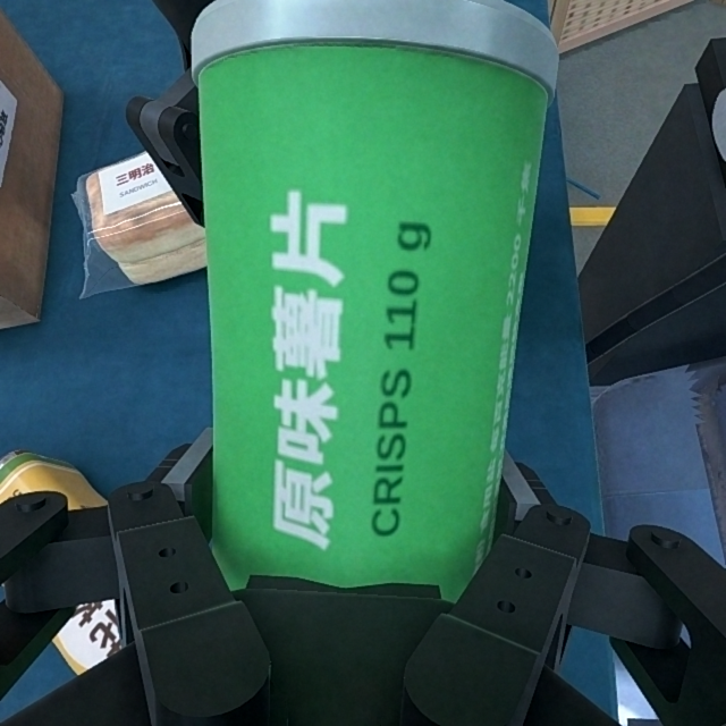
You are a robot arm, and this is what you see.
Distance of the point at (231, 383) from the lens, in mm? 108
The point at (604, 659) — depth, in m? 0.285
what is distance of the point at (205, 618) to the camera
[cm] 6.4
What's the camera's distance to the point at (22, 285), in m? 0.382
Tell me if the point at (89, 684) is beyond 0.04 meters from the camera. yes
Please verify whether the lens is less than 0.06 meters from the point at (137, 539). no
